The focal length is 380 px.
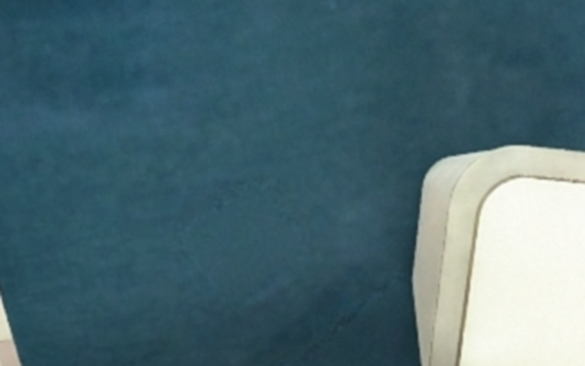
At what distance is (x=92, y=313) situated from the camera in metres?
0.38

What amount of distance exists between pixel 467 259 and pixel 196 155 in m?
0.25

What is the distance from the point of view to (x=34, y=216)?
0.38m

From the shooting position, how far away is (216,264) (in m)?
0.35

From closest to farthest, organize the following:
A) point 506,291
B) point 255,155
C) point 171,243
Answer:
point 506,291 < point 255,155 < point 171,243

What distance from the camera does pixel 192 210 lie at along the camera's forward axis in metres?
0.35

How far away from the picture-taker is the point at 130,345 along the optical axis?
1.232ft

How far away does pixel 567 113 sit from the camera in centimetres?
26.4

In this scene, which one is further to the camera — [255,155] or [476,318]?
[255,155]

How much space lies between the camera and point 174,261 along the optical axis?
0.36 metres

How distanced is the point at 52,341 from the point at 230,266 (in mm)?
172

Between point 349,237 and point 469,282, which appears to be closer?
point 469,282

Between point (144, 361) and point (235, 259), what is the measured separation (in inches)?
5.02

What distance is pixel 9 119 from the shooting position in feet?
1.24

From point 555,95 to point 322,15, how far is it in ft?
0.65

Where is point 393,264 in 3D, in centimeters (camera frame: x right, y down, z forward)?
(8.8, 7.1, 31.1)

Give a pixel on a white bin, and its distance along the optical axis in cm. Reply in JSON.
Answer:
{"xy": [542, 327], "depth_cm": 13.4}

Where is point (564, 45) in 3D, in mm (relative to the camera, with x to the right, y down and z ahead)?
(215, -111, 262)
